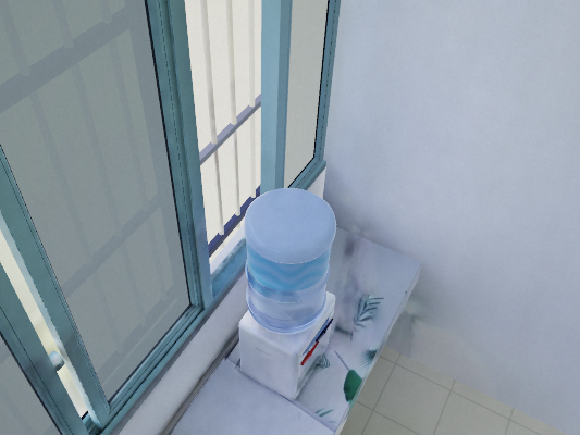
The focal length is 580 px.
Q1. Depth difference? the teal window at (224, 276) vs. the upturned water bottle at (275, 234). Use a full sentence.
A1. Seen from the camera, the teal window at (224, 276) lies further off than the upturned water bottle at (275, 234) by about 0.46 metres.

Q2. Depth difference? the point at (464, 394) vs. the point at (73, 431). Use a full sentence.
A2. Seen from the camera, the point at (464, 394) lies further off than the point at (73, 431) by about 1.48 metres.

Q3. Depth difference? the point at (412, 325) vs. the point at (326, 342). Use a full sentence.
A3. Seen from the camera, the point at (412, 325) lies further off than the point at (326, 342) by about 0.72 metres.

